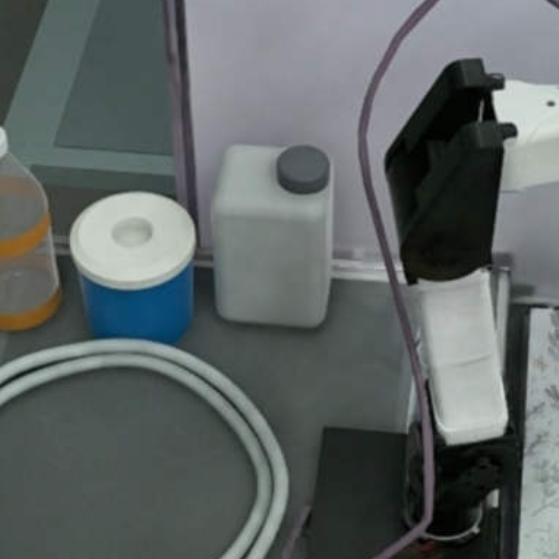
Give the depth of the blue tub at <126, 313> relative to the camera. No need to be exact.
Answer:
1.6m
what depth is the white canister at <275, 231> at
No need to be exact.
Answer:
1.6m
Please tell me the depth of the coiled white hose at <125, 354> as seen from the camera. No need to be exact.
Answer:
1.6m
